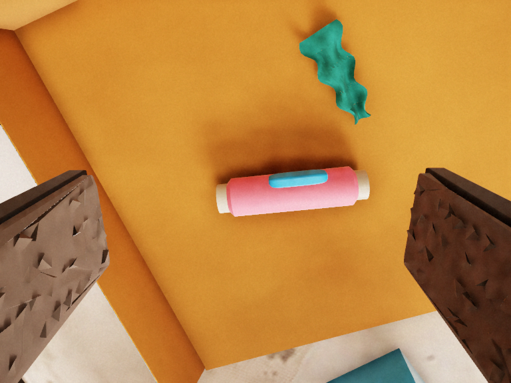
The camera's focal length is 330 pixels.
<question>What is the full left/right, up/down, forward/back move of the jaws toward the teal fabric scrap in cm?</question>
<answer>2.5 cm right / 4.1 cm up / 6.2 cm forward</answer>
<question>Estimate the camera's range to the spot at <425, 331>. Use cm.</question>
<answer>17.7 cm</answer>
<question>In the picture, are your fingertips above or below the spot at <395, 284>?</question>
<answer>above</answer>
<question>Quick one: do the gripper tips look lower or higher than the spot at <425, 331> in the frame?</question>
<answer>higher</answer>
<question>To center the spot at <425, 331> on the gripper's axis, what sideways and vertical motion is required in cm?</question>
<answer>9.1 cm right / 9.8 cm down</answer>
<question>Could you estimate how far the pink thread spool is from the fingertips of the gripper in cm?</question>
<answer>5.4 cm</answer>
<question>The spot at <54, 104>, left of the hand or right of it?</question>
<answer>left</answer>
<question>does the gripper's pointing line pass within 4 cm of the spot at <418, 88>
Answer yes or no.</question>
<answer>no</answer>
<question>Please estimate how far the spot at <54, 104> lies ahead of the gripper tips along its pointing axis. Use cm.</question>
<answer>6.6 cm</answer>
